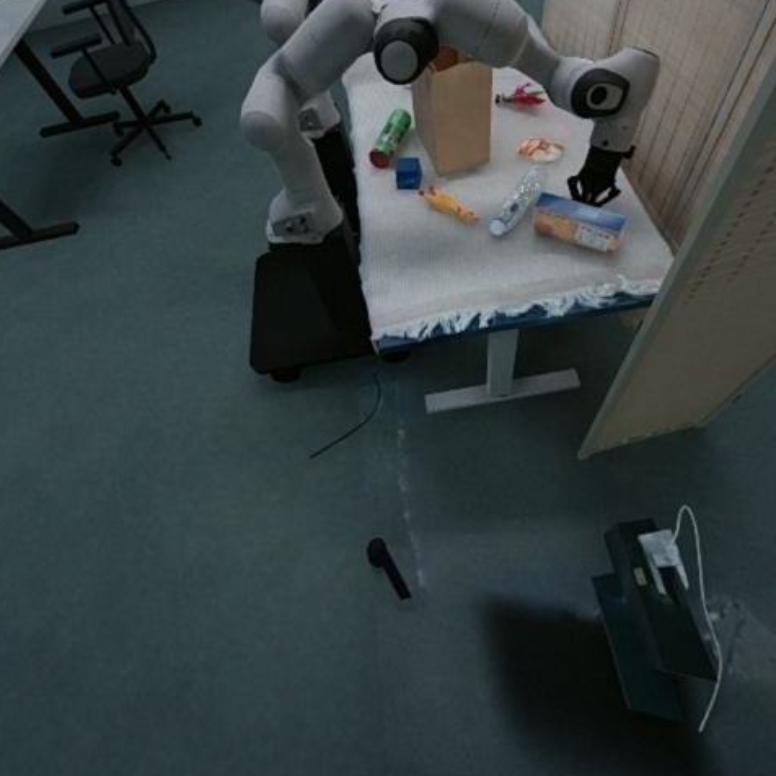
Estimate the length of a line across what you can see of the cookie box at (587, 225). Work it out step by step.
True size ≈ 20.6 cm
Endpoints: (533, 208), (621, 236)
Size in the image = √((621 − 533)² + (236 − 208)²) = 92 px
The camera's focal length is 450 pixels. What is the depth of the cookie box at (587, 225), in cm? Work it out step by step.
Depth = focal length × true size / size in the image = 450 × 20.6 / 92 = 100.8 cm
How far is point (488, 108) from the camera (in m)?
1.183
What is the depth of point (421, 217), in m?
1.243
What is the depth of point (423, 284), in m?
1.121
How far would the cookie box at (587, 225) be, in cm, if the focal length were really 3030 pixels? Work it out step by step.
Depth = focal length × true size / size in the image = 3030 × 20.6 / 92 = 678.5 cm
